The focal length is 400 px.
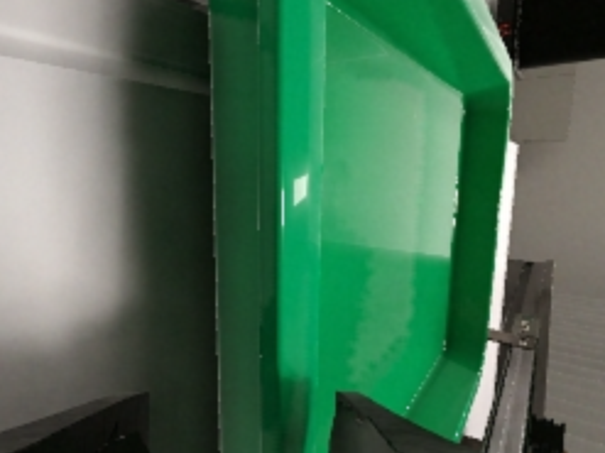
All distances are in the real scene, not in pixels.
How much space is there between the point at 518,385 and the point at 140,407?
406mm

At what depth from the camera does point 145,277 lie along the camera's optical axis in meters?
0.079

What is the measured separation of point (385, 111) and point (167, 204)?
0.123m

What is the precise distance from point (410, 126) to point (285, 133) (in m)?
0.166

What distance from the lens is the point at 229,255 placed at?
0.289 ft

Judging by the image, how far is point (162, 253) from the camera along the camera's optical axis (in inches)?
3.25

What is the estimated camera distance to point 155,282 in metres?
0.081

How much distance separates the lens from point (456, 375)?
1.028ft

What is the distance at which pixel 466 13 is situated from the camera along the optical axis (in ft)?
0.526

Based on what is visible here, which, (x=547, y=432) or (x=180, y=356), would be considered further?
(x=547, y=432)

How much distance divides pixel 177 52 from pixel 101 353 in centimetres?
6.2

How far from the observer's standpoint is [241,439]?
0.092 metres

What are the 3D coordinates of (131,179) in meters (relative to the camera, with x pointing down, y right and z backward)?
(-0.009, -0.034, -0.075)

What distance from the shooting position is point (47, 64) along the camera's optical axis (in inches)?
2.37

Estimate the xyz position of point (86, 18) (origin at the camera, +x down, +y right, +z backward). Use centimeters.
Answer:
(-3.4, -3.6, -6.3)

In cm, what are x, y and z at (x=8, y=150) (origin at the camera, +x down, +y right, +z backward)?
(-1.1, -4.5, -5.6)

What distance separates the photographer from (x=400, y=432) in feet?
0.143

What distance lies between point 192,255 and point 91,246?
0.082ft
